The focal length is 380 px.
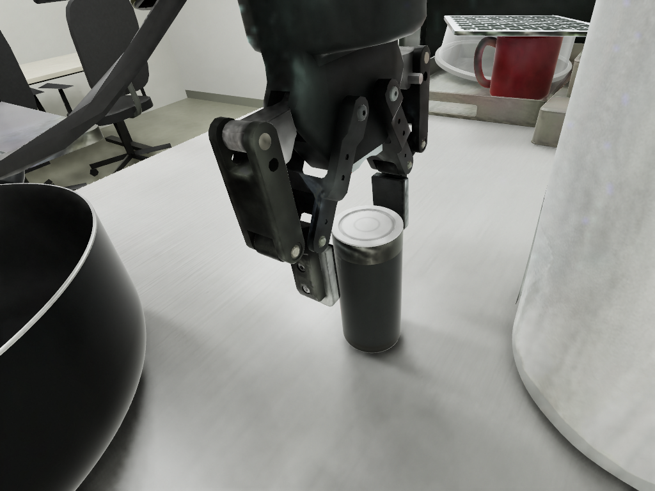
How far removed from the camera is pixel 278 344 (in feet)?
0.87

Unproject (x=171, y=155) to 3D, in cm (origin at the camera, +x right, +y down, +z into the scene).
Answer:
(-23.6, -13.6, 57.1)

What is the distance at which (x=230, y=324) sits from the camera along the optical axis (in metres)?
0.28

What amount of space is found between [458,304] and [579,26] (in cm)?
48.3

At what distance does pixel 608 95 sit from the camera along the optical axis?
0.14 m

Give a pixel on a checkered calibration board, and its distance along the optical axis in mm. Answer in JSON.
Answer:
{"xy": [572, 27], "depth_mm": 500}

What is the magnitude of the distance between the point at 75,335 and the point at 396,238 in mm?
160

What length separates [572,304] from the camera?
6.65 inches

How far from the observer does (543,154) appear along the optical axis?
0.45m

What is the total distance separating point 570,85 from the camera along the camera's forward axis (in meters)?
0.47

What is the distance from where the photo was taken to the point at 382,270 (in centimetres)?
20.6

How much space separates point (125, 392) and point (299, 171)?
15.4 centimetres

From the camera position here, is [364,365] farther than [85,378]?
Yes

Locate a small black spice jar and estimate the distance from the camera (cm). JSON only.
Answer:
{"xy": [366, 312], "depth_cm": 22.5}

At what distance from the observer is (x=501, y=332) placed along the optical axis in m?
0.25

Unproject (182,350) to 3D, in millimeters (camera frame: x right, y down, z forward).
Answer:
(-103, 74, 268)

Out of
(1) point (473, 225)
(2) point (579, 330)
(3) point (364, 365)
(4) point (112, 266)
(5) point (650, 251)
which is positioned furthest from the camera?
(1) point (473, 225)

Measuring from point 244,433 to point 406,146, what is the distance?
0.615 feet

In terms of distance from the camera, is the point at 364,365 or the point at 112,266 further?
the point at 364,365
